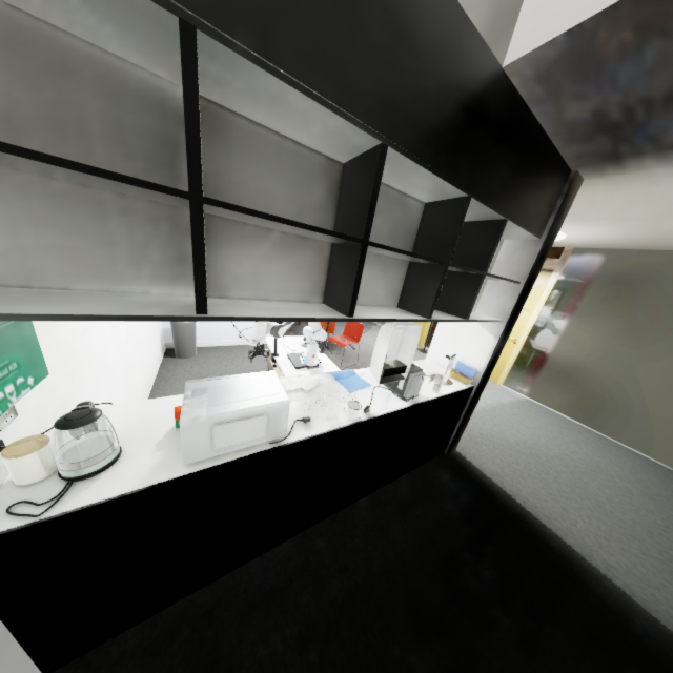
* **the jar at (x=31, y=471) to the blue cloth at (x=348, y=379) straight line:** 157.8 centimetres
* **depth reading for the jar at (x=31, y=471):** 72.5 centimetres
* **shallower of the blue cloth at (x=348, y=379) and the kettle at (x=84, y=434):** the kettle
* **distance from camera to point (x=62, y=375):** 103.8 centimetres
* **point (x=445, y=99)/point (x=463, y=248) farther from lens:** point (x=463, y=248)
